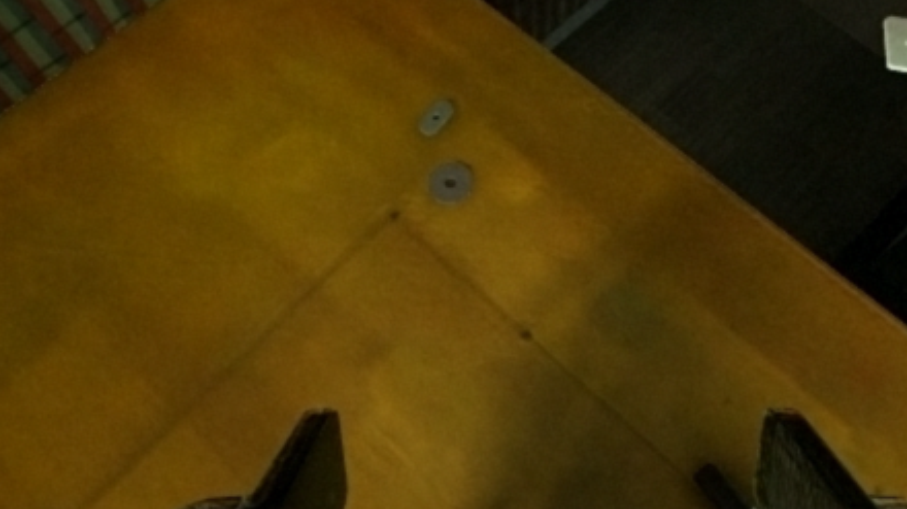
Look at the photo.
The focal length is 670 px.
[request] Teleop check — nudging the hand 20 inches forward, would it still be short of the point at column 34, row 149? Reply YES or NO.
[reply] NO.
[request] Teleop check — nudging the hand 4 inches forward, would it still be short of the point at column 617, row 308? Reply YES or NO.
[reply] YES.
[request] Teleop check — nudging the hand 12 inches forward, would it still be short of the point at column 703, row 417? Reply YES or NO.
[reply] NO.
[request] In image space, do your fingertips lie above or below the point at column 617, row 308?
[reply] The fingertips appear below the point at column 617, row 308 in the frame.
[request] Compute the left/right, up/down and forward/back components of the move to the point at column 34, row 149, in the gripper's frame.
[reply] The gripper should go 28.7 centimeters left, 3.5 centimeters up and 26.5 centimeters forward.
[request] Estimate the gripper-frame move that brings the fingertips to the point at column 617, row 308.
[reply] In the end effector's own frame, reaching the point at column 617, row 308 takes a move of 4.4 centimeters right, 4.1 centimeters down and 20.4 centimeters forward.
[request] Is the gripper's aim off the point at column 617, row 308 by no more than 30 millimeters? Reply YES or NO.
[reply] NO.
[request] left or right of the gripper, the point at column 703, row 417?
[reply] Right, no doubt.
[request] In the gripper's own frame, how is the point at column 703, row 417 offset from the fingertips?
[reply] In the end effector's own frame, reaching the point at column 703, row 417 takes a move of 8.5 centimeters right, 8.7 centimeters down and 16.7 centimeters forward.
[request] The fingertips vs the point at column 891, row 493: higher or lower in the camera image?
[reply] In the camera image, the fingertips appear higher than the point at column 891, row 493.
